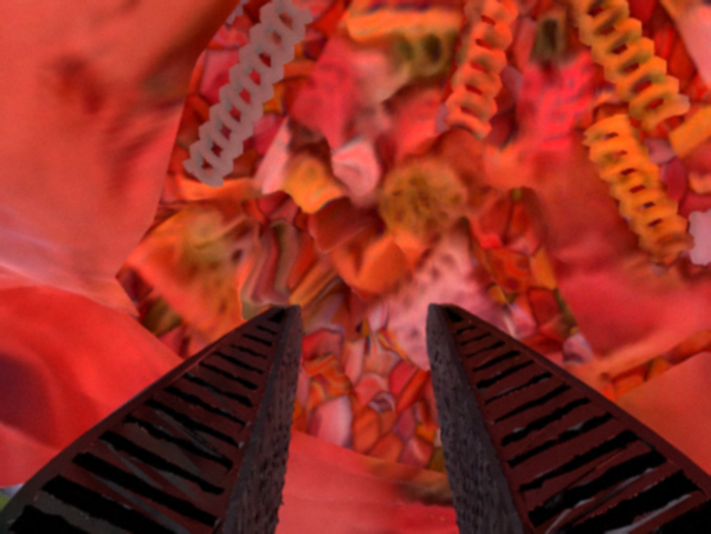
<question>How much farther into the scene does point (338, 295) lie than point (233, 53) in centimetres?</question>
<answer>3.5</answer>
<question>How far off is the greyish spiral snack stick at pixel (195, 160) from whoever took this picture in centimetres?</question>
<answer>12.9</answer>
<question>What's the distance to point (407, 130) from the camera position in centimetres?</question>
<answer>13.0</answer>
